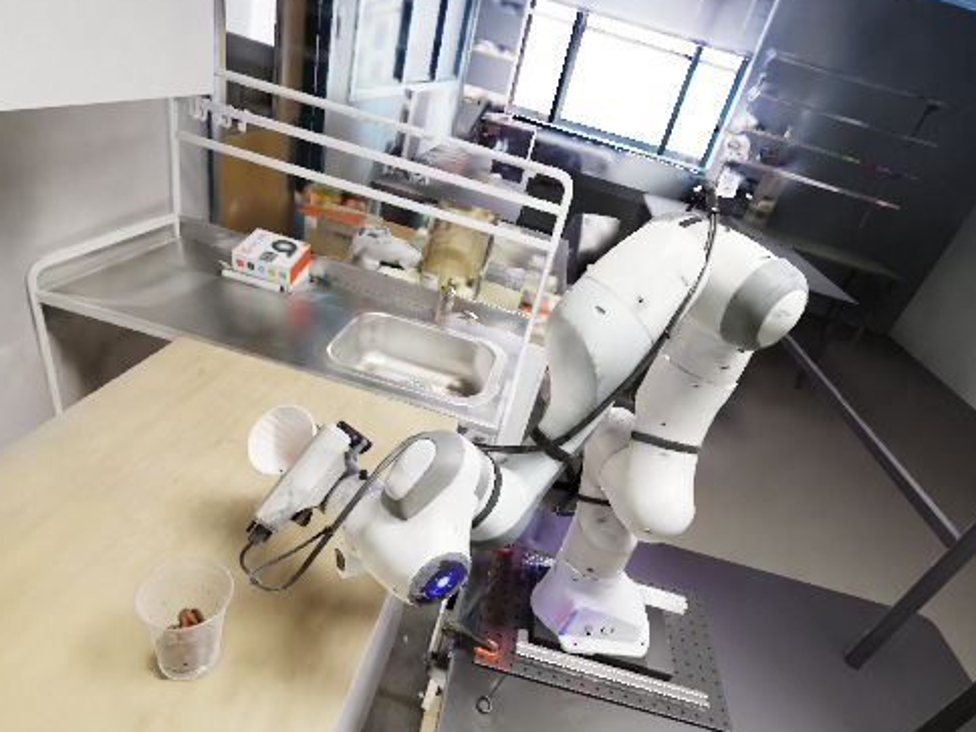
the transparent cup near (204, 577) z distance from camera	68.8 centimetres
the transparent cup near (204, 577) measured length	14.0 centimetres
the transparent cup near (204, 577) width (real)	8.9 centimetres
